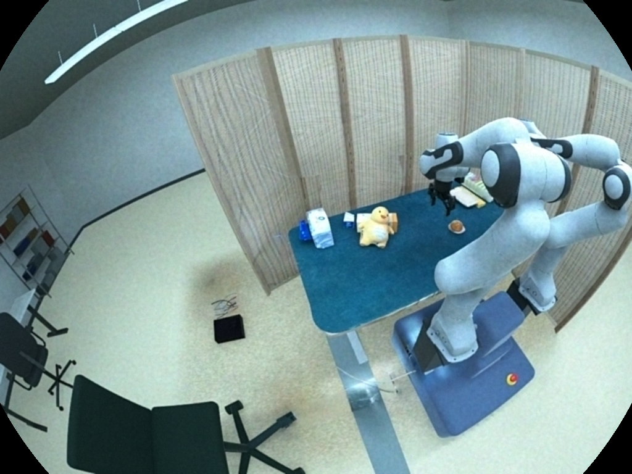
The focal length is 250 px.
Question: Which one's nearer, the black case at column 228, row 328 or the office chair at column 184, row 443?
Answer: Closer: the office chair

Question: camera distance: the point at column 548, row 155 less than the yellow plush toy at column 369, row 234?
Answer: Yes.

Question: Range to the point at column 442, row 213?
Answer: I'd estimate 130.0 cm.

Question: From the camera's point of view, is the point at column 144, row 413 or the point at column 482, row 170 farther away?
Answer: The point at column 144, row 413 sits farther back.

